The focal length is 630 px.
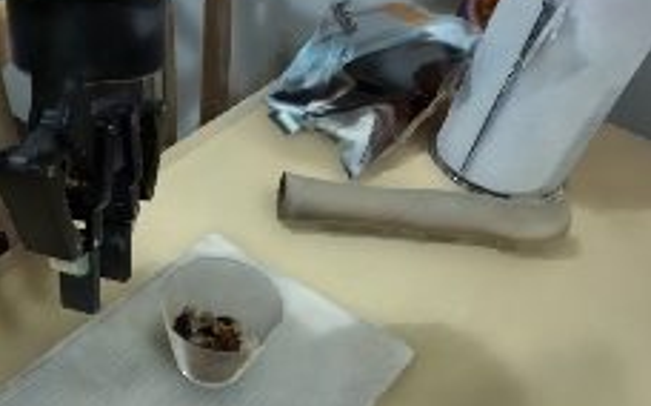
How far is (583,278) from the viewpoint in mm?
678

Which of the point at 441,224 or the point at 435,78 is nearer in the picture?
the point at 441,224

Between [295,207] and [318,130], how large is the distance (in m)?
0.176

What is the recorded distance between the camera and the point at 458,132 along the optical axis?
29.37 inches

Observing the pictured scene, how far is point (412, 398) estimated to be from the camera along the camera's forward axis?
51.1 centimetres

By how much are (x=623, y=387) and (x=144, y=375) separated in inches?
15.59

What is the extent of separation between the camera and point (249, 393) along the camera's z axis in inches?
18.36

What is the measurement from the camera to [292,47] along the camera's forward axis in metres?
1.200

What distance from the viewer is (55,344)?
1.500 ft

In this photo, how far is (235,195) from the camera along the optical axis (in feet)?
2.135

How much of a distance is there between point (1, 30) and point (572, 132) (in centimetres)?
59.0

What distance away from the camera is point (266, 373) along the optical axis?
48.5 cm

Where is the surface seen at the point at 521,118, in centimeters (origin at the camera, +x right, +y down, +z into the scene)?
(18.0, -7.7, 69.4)

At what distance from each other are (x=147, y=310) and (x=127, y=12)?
11.77 inches

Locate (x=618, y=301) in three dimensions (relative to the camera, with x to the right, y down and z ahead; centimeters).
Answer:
(26.2, 9.7, 66.3)
